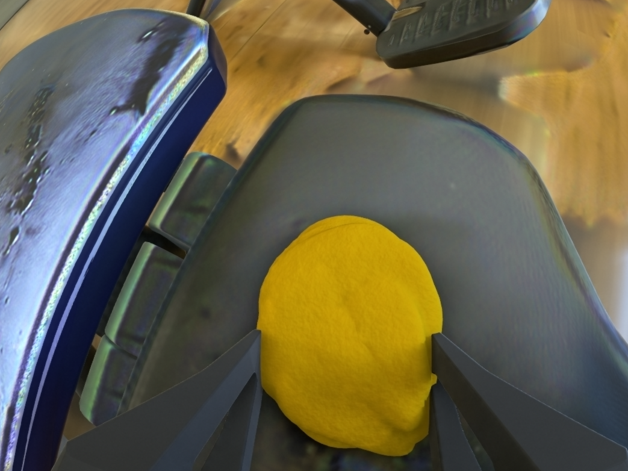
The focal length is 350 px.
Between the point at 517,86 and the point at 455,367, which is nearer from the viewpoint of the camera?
the point at 455,367

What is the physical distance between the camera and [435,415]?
0.289 ft

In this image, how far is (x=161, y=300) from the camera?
0.177 m

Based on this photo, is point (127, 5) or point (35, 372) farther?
point (127, 5)

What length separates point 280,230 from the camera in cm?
14.0

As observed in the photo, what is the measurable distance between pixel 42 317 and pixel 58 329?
1.2cm

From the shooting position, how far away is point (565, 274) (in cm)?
11.6

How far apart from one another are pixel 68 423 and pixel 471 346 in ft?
2.682

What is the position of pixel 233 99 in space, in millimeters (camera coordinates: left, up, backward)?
(197, 323, -773)

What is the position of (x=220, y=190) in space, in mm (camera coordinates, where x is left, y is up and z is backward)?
(56, 26, -198)

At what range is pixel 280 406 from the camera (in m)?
0.104

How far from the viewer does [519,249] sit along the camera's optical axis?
0.124 metres

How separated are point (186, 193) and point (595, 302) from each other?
21.4 centimetres

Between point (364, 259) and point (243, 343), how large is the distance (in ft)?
0.151

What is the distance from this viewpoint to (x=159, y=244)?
0.671 feet

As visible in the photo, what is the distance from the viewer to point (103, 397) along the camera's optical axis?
0.156 meters

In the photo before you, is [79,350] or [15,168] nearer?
[79,350]
